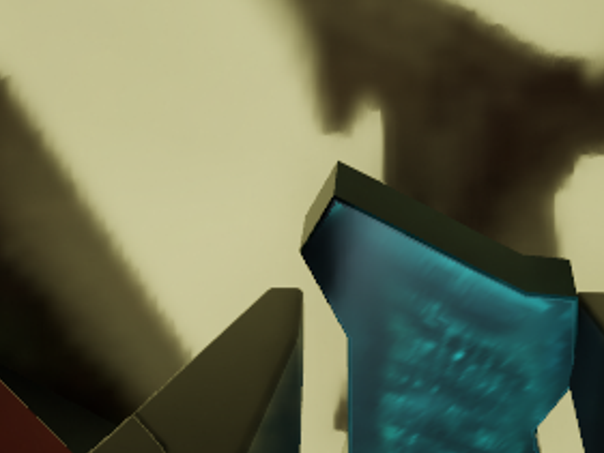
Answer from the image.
Question: If I'm looking through this camera, how far away is the teal ribbed block at (403,269)? Answer in a sentence.
Answer: The estimated depth of the teal ribbed block at (403,269) from the camera is 10.1 cm.

Question: Who is nearer to the camera, point (510,183) or point (151,426)? Answer in a sentence.
Answer: The nearer to the camera, of point (510,183) and point (151,426), is point (151,426).

Question: If I'm looking through this camera, how far away is point (514,235)? Answer in a sentence.
Answer: The camera's distance to point (514,235) comes out to 13.5 cm.

Question: please estimate depth for point (489,295)
Answer in a sentence.
Answer: In camera coordinates, point (489,295) has a depth of 10.2 cm.

Question: Find the depth of point (93,327). Answer in a sentence.
Answer: Point (93,327) is at a depth of 15.8 cm.

Question: which is deeper point (555,301) or point (218,166)
Answer in a sentence.
Answer: In this photo, of point (555,301) and point (218,166), the more distant one is point (218,166).

